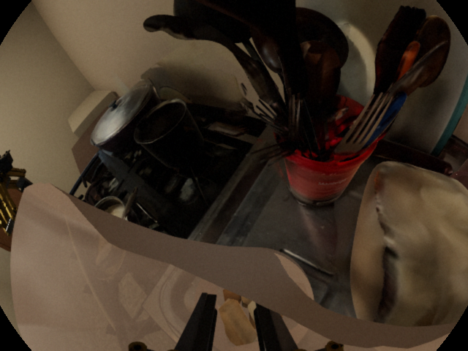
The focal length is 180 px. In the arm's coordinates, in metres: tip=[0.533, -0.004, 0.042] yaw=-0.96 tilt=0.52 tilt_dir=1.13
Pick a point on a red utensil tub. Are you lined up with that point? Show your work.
Red utensil tub: pixel (311, 180)
Where the gripper would land: (249, 297)
Gap right in the image ≈ 0.078 m
Gap up in the image ≈ 0.114 m
Image right, in the arm's axes = (cos(yaw), sin(yaw)) = (cos(-0.96), sin(-0.96)) = (0.574, -0.819)
Image up, in the arm's axes = (-sin(yaw), cos(yaw)) = (0.819, 0.574)
Move = gap right * image right + gap up * image up = 0.078 * (0.574, -0.819) + 0.114 * (0.819, 0.574) = (0.138, 0.002) m
Target = tip + move = (0.533, -0.004) + (0.138, 0.002) = (0.671, -0.002) m
Distance to move = sqrt(0.138^2 + 0.002^2) = 0.138 m
Lined up (within 0.02 m)? 0.138 >= 0.02, so no
